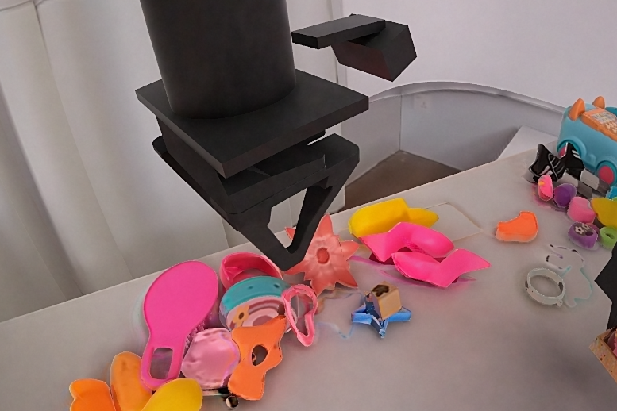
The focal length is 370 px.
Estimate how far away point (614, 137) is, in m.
0.369
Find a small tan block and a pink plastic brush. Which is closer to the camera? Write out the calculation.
Small tan block: at (385, 303), depth ≈ 27.5 cm
Pink plastic brush: at (188, 301), depth ≈ 30.5 cm
Compare the depths: 27.5 < 30.5
Closer: small tan block
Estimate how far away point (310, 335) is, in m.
0.278
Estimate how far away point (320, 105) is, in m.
0.135
